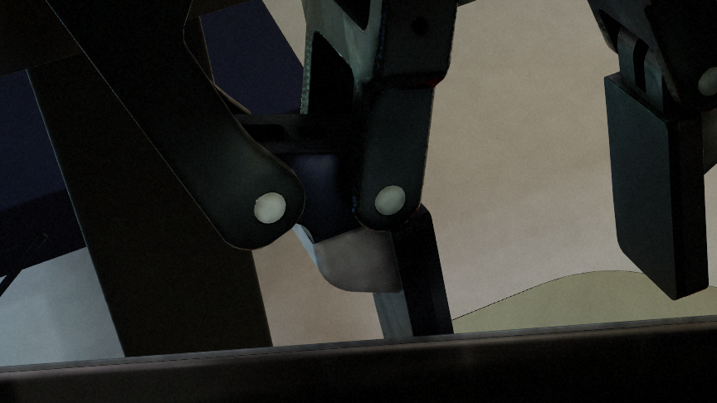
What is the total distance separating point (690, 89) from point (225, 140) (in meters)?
0.08

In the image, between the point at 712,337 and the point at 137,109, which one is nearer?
the point at 137,109

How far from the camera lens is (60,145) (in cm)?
82.1

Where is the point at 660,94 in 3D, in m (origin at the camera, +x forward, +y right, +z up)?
(0.240, 0.050, 0.018)

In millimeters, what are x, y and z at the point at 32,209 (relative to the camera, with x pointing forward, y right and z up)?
(1516, -338, -8)

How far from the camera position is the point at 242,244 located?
21.6cm

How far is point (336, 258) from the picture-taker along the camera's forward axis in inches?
9.09

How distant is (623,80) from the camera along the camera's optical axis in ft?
0.83

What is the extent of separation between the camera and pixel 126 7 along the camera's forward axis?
0.19 m

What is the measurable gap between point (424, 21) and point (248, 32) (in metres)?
1.48

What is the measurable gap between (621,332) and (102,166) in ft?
2.10

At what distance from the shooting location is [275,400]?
226 mm

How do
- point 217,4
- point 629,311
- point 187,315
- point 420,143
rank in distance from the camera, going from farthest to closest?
point 187,315, point 217,4, point 629,311, point 420,143

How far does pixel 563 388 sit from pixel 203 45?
0.61 m

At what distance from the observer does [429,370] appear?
228 mm

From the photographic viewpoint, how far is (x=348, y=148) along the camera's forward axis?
0.22m

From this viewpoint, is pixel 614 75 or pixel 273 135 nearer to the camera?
pixel 273 135

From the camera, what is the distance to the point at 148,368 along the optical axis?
23.5 cm

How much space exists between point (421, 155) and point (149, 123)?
0.142 feet

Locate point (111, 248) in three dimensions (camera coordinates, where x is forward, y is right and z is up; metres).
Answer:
(0.887, -0.150, -0.029)

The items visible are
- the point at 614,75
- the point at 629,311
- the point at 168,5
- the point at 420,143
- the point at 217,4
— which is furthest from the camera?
the point at 217,4

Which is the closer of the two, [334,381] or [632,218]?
[334,381]
